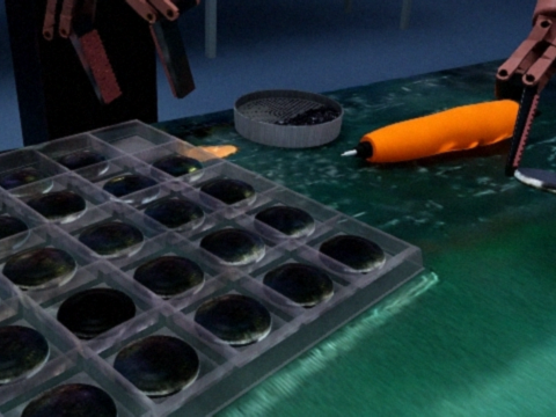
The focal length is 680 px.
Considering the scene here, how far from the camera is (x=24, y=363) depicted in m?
0.350

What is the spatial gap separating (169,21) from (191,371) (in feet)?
0.869

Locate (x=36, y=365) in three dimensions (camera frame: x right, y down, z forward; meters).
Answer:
(-0.125, 0.082, 0.351)

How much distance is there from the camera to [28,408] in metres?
0.323

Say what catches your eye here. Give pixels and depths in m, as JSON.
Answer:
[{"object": "orange screwdriver", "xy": [410, 139], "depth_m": 0.616}, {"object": "round perforated dish", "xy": [290, 108], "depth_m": 0.703}]

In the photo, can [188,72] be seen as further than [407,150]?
No

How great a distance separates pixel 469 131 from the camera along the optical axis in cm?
64.0

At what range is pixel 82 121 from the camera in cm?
79.2

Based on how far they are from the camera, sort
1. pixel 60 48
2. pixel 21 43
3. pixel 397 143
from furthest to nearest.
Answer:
1. pixel 21 43
2. pixel 60 48
3. pixel 397 143

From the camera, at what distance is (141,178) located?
21.47 inches

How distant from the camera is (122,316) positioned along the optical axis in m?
0.388

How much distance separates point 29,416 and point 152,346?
7.2 centimetres

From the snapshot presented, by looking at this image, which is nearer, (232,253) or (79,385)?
(79,385)

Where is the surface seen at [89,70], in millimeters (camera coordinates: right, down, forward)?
(-150, -111, 541)

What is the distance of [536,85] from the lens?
0.481 m

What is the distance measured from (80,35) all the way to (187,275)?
0.227 m

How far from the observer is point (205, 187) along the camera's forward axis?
542mm

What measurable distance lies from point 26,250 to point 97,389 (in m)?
0.147
